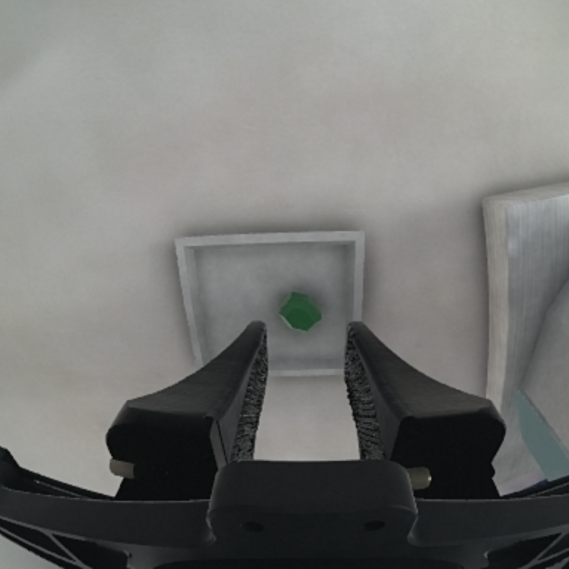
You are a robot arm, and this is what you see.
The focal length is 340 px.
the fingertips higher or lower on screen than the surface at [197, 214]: Lower
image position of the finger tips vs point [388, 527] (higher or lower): Higher
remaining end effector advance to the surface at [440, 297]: 0.04m
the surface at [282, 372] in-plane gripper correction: Left 0.01m / down 0.04m
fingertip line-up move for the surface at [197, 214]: Left 0.05m / up 0.04m
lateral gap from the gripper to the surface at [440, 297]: Right 0.07m
